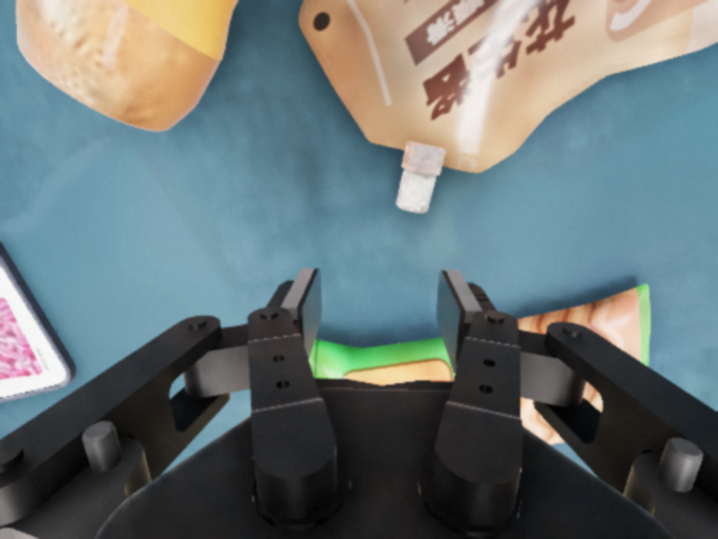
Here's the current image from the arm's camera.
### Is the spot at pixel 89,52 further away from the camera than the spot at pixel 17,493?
yes

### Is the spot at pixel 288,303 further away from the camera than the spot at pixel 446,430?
yes

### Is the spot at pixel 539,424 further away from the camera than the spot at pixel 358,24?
yes

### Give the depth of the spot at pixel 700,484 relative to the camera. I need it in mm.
68

